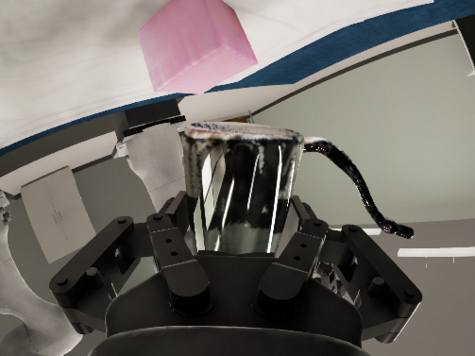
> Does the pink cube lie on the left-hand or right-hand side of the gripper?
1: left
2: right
1
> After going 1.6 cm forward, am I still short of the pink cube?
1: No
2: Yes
2
